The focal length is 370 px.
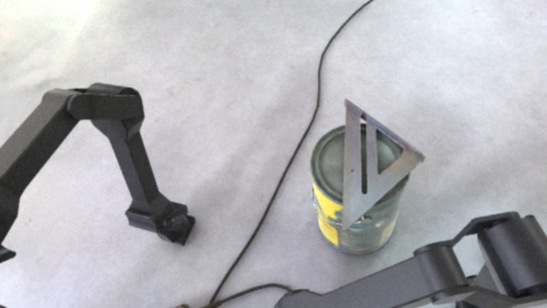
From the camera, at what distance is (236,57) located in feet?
3.770

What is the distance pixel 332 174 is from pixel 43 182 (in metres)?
0.811

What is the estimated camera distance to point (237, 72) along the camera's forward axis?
1.112 m

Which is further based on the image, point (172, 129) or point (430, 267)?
point (172, 129)

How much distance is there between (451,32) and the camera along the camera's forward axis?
1.064 m

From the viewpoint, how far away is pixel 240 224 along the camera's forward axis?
840 millimetres

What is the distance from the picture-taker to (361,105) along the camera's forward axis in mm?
971

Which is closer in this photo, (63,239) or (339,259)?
(339,259)

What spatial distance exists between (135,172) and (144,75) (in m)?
0.616

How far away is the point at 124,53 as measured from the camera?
1249mm

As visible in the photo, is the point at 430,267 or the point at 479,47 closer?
the point at 430,267

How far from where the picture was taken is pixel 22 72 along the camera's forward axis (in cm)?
127.7

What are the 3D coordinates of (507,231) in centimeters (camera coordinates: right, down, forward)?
(22.4, 7.4, 34.8)

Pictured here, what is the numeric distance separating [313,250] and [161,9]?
1.056m

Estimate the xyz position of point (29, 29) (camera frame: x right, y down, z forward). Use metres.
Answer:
(-0.927, -0.474, 1.419)

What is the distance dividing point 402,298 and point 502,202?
55.3 centimetres

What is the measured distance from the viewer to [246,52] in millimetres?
1157
